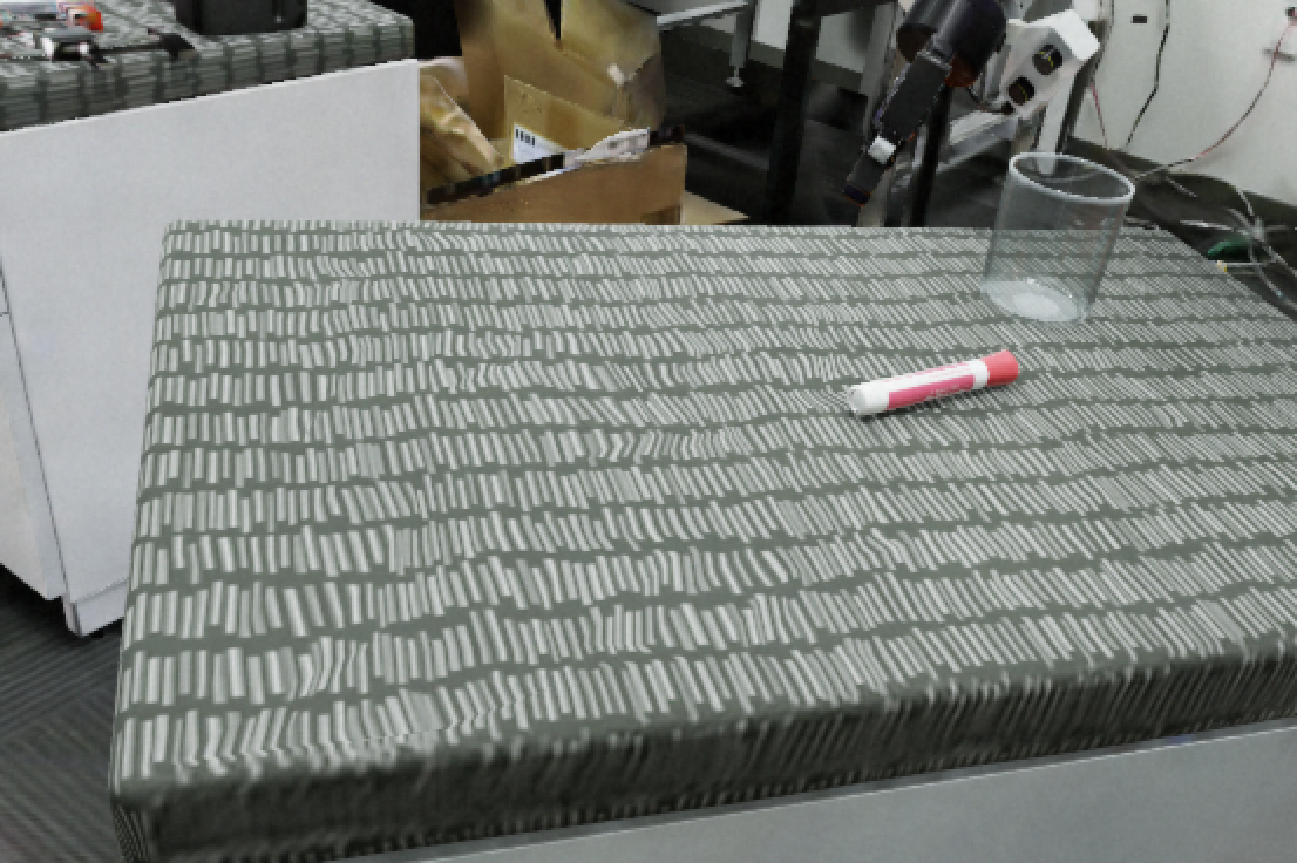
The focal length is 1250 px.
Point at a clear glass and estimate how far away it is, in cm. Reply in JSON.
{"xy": [1042, 223], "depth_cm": 78.3}
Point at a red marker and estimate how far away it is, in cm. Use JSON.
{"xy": [873, 402], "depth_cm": 68.1}
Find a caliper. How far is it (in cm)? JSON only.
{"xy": [52, 43], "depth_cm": 100.9}
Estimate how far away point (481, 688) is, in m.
0.477
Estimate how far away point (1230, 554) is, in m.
0.629
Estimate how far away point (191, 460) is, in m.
0.569
